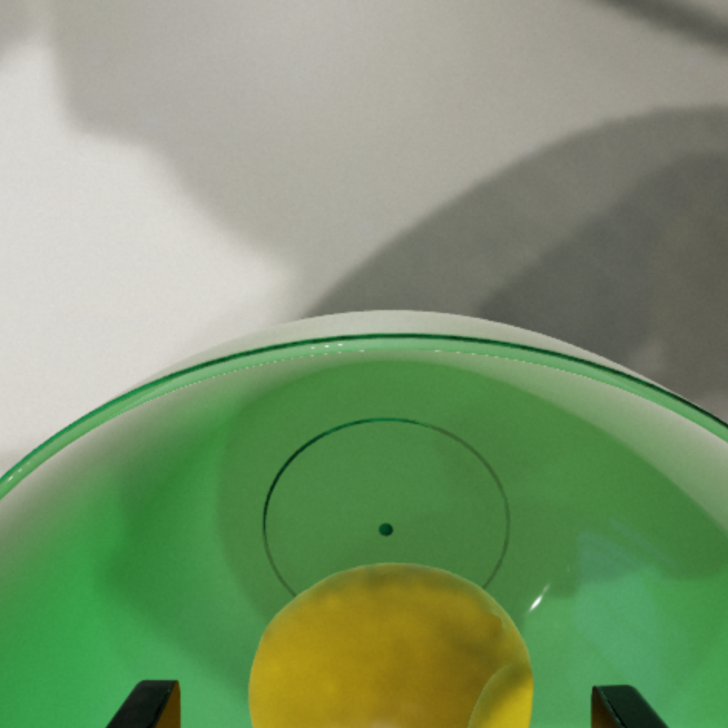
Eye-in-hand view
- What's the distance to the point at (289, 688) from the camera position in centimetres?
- 17.3 cm.
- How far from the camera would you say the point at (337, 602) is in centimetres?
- 18.2 cm.
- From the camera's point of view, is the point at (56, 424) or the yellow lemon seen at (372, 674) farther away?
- The point at (56, 424).
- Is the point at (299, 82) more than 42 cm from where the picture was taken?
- Nope.
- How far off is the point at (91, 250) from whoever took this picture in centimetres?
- 18.7 cm.
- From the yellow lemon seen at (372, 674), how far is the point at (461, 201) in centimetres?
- 9.7 cm.
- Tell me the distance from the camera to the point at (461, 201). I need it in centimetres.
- 18.3 cm.
